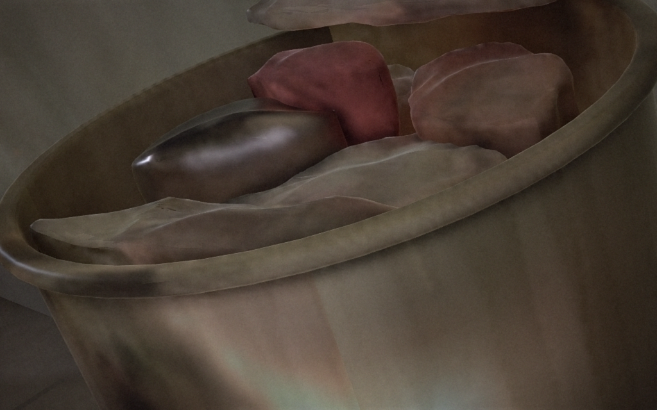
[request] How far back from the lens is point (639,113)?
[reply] 12.6 in
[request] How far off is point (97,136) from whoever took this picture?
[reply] 16.5 in
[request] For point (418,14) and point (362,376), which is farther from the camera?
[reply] Point (418,14)
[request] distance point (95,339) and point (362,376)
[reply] 2.9 in
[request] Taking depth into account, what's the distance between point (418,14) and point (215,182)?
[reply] 3.2 in
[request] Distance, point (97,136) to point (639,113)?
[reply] 7.3 in
